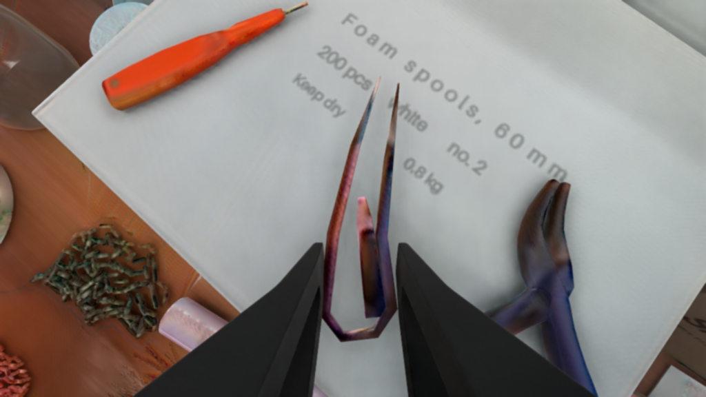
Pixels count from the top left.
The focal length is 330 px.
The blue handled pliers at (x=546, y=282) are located 83 mm from the end effector's fingertips.
